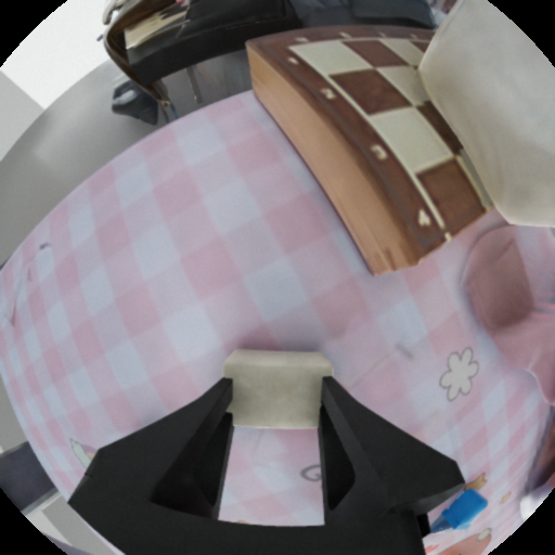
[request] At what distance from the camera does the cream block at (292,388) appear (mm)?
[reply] 91 mm
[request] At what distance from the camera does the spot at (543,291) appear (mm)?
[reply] 94 mm
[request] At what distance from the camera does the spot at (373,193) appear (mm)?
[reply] 79 mm
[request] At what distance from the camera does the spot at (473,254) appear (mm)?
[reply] 120 mm
